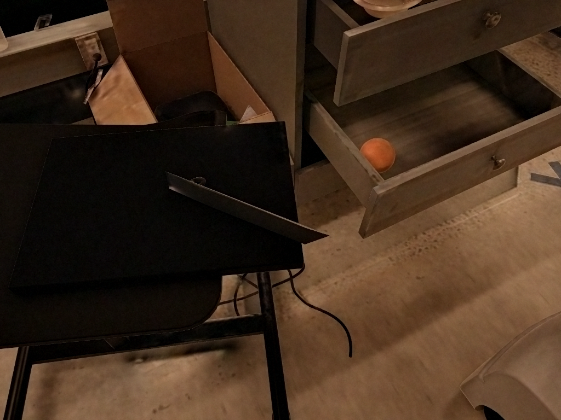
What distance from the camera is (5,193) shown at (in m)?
0.629

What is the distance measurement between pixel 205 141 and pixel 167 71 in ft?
2.757

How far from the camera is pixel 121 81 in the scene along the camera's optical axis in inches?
48.35

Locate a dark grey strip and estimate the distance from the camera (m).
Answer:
(247, 212), 0.554 m

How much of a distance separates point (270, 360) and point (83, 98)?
1.086 meters

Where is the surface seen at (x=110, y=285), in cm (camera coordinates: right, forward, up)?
(-21.1, 53.7, -9.4)

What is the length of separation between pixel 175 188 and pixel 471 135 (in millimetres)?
774

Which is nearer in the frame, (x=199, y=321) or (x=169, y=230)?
(x=199, y=321)

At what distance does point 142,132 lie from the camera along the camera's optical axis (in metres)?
0.669

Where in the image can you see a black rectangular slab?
(102, 186)

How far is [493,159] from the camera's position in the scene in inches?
36.05

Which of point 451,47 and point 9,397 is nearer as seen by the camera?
point 451,47

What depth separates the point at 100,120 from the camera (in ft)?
4.013

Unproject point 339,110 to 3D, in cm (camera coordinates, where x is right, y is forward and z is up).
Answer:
(15.1, 110.7, 25.5)

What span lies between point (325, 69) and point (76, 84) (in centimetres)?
83.2

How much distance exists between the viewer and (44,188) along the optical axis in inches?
23.92

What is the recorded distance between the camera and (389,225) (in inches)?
36.87

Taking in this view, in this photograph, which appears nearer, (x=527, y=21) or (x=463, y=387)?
(x=527, y=21)

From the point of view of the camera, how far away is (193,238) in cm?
55.7
